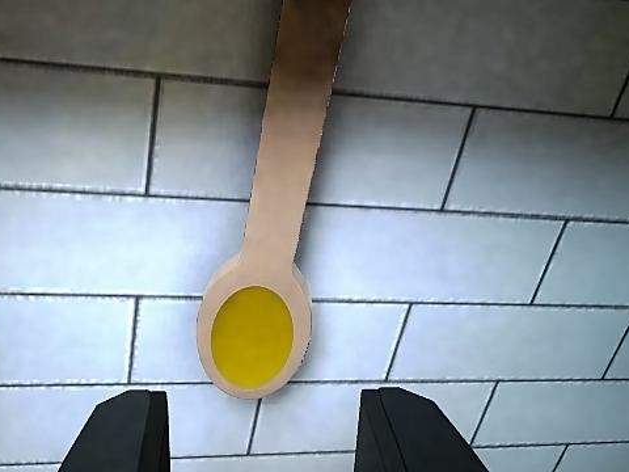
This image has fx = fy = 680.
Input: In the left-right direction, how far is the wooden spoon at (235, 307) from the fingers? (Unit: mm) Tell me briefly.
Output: Maybe 5 mm left.
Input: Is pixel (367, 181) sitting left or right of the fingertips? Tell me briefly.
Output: Right, no doubt.
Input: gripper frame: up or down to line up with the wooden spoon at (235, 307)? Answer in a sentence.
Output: Shift down.
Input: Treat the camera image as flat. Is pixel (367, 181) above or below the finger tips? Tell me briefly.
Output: Pixel (367, 181) appears above the finger tips in the camera image.
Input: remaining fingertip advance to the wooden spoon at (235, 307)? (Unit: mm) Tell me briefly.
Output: About 87 mm along the axis.
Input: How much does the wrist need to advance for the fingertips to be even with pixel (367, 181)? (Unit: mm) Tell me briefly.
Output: Around 113 mm to go.
